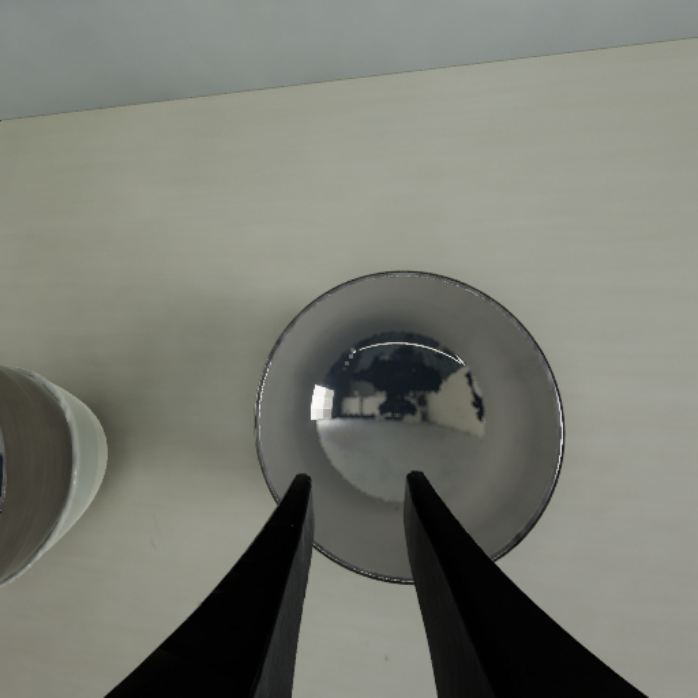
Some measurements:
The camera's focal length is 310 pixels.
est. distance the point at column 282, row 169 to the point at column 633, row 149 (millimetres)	262
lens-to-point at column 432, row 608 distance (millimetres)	73
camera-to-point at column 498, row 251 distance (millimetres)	221
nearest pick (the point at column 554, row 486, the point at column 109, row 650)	point at column 554, row 486
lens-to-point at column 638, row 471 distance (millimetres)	185
